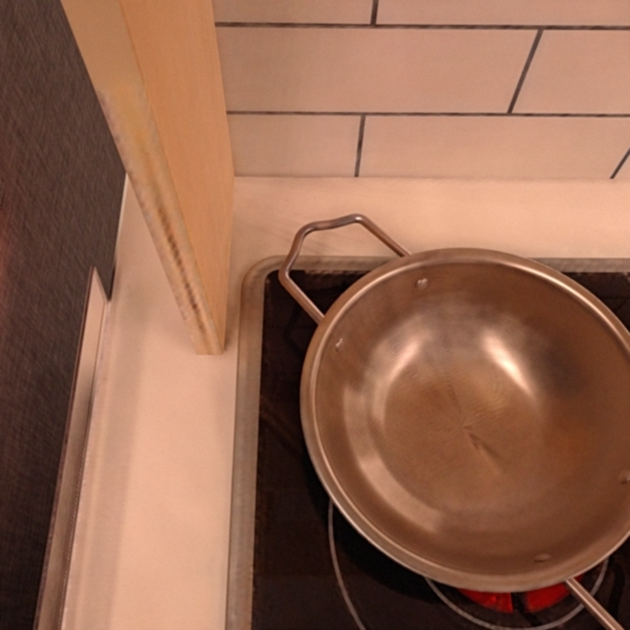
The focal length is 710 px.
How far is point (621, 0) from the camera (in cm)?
19.8
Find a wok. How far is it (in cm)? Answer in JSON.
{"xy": [485, 365], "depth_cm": 23.3}
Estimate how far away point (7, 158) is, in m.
0.358
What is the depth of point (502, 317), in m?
0.231
